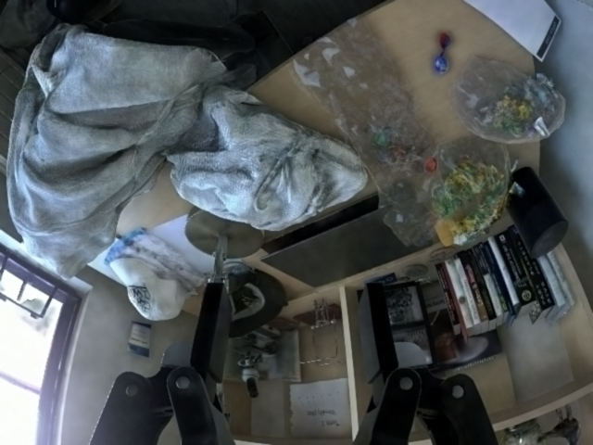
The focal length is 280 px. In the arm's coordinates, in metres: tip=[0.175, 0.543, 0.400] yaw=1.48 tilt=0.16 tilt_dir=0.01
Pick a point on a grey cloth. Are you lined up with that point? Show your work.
Grey cloth: pixel (276, 182)
Where the gripper would land: (291, 59)
Error right in the picture ≈ -0.023 m
Error up in the picture ≈ -0.138 m
Picture right, in the arm's axes = (cos(yaw), sin(yaw)) = (cos(1.48), sin(1.48)) = (0.091, 0.996)
Picture up, in the arm's axes = (-sin(yaw), cos(yaw)) = (-0.996, 0.091)
Move = error right × picture right + error up × picture up = -0.023 × (0.091, 0.996) + (-0.138) × (-0.996, 0.091) = (0.135, -0.035) m
New position = tip + move = (0.175, 0.543) + (0.135, -0.035) = (0.310, 0.508) m
Length of the move = √(0.135² + (-0.035)²) = 0.139 m
Lined up (within 0.02 m)? 0.139 ≥ 0.02, so no
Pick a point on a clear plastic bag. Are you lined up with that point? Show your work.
Clear plastic bag: pixel (351, 94)
Where the gripper would land: (291, 59)
Error right in the picture ≈ 0.080 m
Error up in the picture ≈ -0.042 m
Picture right, in the arm's axes = (cos(yaw), sin(yaw)) = (cos(1.48), sin(1.48)) = (0.091, 0.996)
Picture up, in the arm's axes = (-sin(yaw), cos(yaw)) = (-0.996, 0.091)
Move = error right × picture right + error up × picture up = 0.080 × (0.091, 0.996) + (-0.042) × (-0.996, 0.091) = (0.049, 0.076) m
New position = tip + move = (0.175, 0.543) + (0.049, 0.076) = (0.224, 0.619) m
Length of the move = √(0.049² + 0.076²) = 0.090 m
Lined up (within 0.02 m)? 0.090 ≥ 0.02, so no
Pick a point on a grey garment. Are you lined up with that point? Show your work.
Grey garment: pixel (112, 141)
Where the gripper would land: (291, 59)
Error right in the picture ≈ -0.189 m
Error up in the picture ≈ -0.018 m
Picture right, in the arm's axes = (cos(yaw), sin(yaw)) = (cos(1.48), sin(1.48)) = (0.091, 0.996)
Picture up, in the arm's axes = (-sin(yaw), cos(yaw)) = (-0.996, 0.091)
Move = error right × picture right + error up × picture up = -0.189 × (0.091, 0.996) + (-0.018) × (-0.996, 0.091) = (0.001, -0.190) m
New position = tip + move = (0.175, 0.543) + (0.001, -0.190) = (0.176, 0.353) m
Length of the move = √(0.001² + (-0.190)²) = 0.190 m
Lined up (within 0.02 m)? 0.190 ≥ 0.02, so no
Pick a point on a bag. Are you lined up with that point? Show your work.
Bag: pixel (498, 94)
Where the gripper would land: (291, 59)
Error right in the picture ≈ 0.292 m
Error up in the picture ≈ 0.001 m
Picture right, in the arm's axes = (cos(yaw), sin(yaw)) = (cos(1.48), sin(1.48)) = (0.091, 0.996)
Picture up, in the arm's axes = (-sin(yaw), cos(yaw)) = (-0.996, 0.091)
Move = error right × picture right + error up × picture up = 0.292 × (0.091, 0.996) + 0.001 × (-0.996, 0.091) = (0.026, 0.291) m
New position = tip + move = (0.175, 0.543) + (0.026, 0.291) = (0.201, 0.834) m
Length of the move = √(0.026² + 0.291²) = 0.292 m
Lined up (within 0.02 m)? 0.292 ≥ 0.02, so no
